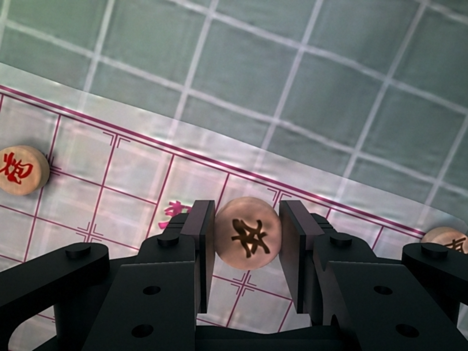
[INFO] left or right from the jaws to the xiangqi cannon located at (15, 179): Left
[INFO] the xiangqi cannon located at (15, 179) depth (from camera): 172mm
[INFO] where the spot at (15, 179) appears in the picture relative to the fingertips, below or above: Above
